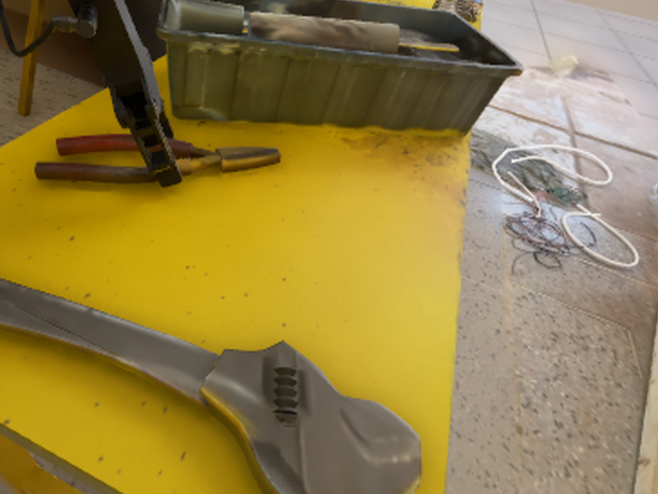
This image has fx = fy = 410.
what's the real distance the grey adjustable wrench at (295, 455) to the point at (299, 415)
18mm
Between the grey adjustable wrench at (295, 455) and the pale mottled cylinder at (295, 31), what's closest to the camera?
the grey adjustable wrench
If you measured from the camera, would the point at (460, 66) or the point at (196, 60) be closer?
the point at (196, 60)
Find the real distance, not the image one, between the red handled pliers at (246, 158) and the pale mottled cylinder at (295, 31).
117mm
